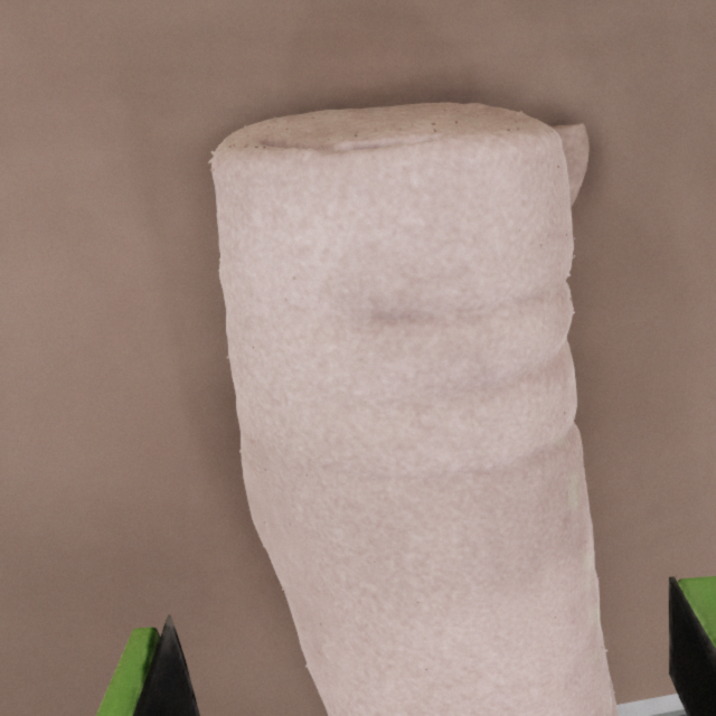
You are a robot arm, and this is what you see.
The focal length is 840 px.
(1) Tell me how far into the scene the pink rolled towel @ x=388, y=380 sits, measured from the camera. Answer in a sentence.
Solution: The pink rolled towel @ x=388, y=380 is at a depth of 182 mm.
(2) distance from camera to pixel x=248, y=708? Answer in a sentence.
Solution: From the lens, pixel x=248, y=708 is about 315 mm away.
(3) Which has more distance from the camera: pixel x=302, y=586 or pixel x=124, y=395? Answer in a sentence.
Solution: For pixel x=124, y=395 versus pixel x=302, y=586, the deeper object is pixel x=124, y=395.
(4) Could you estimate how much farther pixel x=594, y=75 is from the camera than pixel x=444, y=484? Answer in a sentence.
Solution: The depth of pixel x=594, y=75 minus the depth of pixel x=444, y=484 comes out to 36 mm.
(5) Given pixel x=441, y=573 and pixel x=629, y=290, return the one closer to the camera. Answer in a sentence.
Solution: Between pixel x=441, y=573 and pixel x=629, y=290, the one that comes first in depth is pixel x=441, y=573.
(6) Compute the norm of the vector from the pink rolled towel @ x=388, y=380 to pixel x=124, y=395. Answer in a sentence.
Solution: distance from the pink rolled towel @ x=388, y=380 to pixel x=124, y=395 is roughly 121 mm
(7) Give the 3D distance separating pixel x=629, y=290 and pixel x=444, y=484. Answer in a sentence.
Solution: Pixel x=629, y=290 and pixel x=444, y=484 are 97 mm apart.
